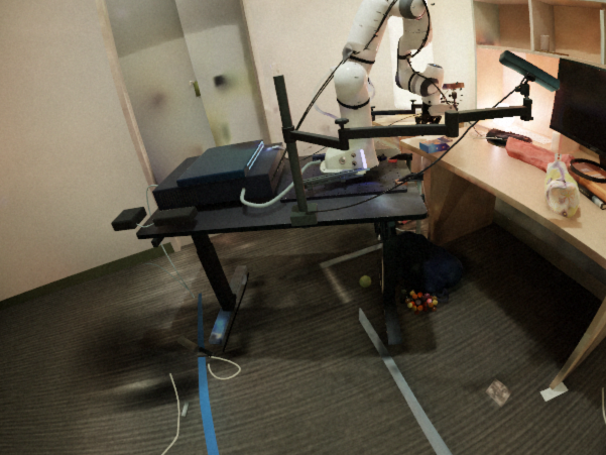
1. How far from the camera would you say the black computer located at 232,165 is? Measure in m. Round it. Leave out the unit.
1.1
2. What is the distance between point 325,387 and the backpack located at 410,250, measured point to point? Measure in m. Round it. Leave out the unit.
0.9
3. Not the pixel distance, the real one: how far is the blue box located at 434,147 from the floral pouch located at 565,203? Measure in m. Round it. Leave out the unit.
0.7
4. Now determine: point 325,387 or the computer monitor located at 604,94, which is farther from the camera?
point 325,387
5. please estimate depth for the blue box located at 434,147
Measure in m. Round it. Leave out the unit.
1.4
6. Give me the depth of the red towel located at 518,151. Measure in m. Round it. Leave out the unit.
1.2
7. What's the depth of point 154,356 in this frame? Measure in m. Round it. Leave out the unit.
1.5
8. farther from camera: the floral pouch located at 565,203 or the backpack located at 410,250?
backpack
